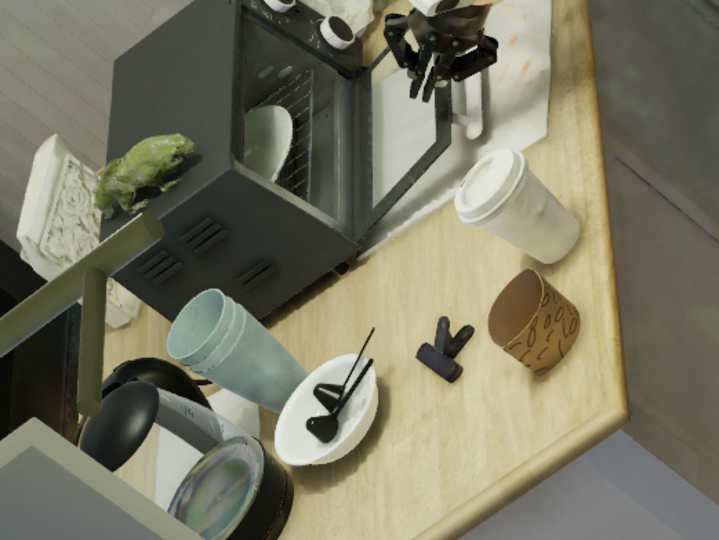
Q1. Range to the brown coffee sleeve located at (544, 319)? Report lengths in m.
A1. 4.24 m.

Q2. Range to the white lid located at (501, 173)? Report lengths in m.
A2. 4.31 m.

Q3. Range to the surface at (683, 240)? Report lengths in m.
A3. 4.58 m.

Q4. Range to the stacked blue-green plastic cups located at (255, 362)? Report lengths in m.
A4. 4.52 m.

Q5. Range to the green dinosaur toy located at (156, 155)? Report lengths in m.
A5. 4.60 m.

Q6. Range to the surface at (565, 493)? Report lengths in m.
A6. 4.24 m.

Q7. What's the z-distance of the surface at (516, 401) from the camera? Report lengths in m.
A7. 4.28 m.

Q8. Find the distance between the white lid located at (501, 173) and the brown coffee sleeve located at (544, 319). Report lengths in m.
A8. 0.17 m.

